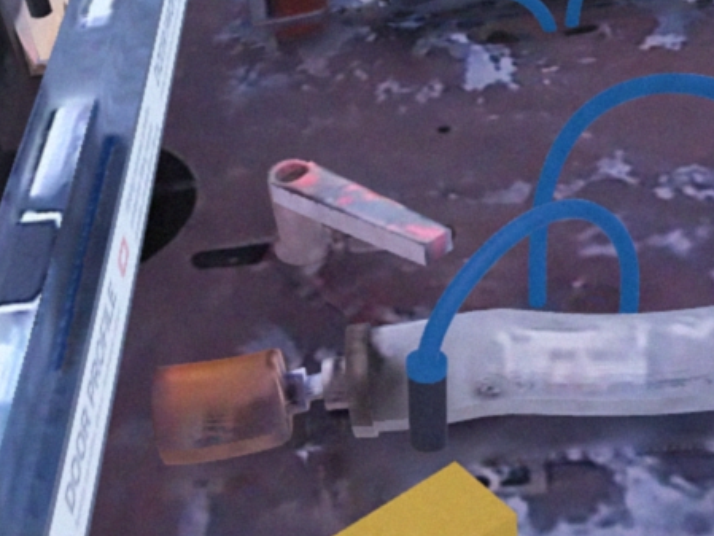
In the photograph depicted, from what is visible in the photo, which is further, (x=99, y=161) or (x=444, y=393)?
(x=99, y=161)

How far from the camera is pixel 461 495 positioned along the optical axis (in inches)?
12.85

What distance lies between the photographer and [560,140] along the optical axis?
0.383 metres

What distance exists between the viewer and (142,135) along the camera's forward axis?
1.558 feet

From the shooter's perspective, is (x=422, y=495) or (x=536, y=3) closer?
(x=422, y=495)

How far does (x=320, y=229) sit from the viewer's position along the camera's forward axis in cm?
43.5

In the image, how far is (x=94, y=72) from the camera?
0.484m

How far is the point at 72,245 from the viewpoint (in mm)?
398

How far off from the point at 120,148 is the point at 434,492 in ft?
0.641

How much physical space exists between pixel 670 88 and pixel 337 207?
109mm

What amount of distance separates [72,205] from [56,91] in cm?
9.2

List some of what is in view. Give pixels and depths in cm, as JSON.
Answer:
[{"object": "long profile bar", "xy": [10, 516], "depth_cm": 31.6}]

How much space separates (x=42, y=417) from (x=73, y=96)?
171 millimetres

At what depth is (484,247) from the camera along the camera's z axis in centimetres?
33.4

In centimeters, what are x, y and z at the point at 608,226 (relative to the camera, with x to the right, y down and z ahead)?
(7.7, -1.3, 36.9)

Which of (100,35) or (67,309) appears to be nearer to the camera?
(67,309)

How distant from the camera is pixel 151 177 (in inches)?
19.05

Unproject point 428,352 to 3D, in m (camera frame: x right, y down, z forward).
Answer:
(0.020, 0.023, 0.327)
